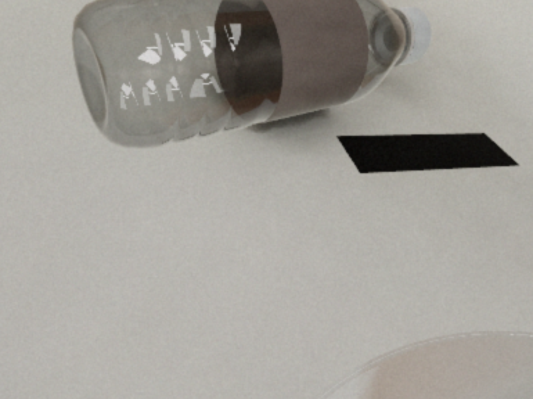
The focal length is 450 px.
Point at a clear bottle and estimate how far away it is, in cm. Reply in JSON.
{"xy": [303, 45], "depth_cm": 17.7}
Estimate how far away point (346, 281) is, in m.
0.148
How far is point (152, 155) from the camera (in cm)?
18.5
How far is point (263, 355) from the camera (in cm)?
12.4
